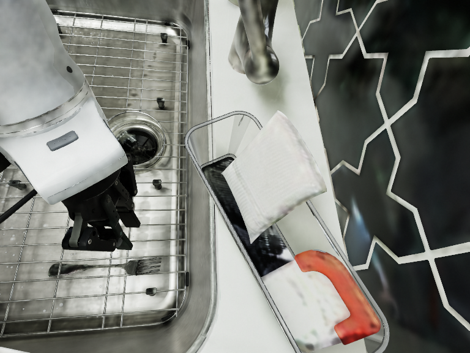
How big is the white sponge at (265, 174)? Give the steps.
Real size ≈ 6.9 cm
Endpoints: (246, 146), (291, 211)
Size in the image = √((291 - 246)² + (211 - 146)²) = 79 px
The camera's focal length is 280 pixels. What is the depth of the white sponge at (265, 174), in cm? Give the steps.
Distance from the camera = focal length · real size / size in the image = 280 · 6.9 / 79 = 24.5 cm
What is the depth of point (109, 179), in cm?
28.1
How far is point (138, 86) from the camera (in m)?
0.638
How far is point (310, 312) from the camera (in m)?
0.239
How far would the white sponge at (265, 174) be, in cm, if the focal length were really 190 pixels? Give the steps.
Distance from the camera = focal length · real size / size in the image = 190 · 6.9 / 79 = 16.6 cm
